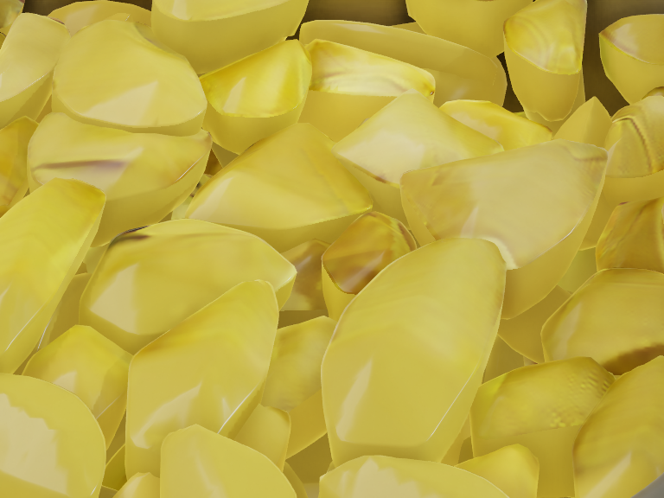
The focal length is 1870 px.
Please verify whether the lens is less than 0.49m from the surface at column 391, row 485. Yes or no?
yes

For the surface at column 490, row 422 and the potato wedge @ column 156, row 93, whose distance to the camera is larger?
the potato wedge @ column 156, row 93

If I'm looking through this camera, how far away is the surface at column 634, row 295?
0.420m

